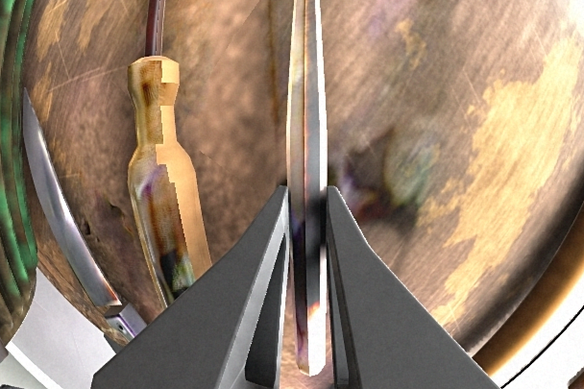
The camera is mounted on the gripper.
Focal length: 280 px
Does reaching the amber handled screwdriver mean moving the hand left or right?
=> left
How far forward along the gripper's pointing direction does the amber handled screwdriver sit relative to the gripper's fingertips in centimeters?
=> 1.6
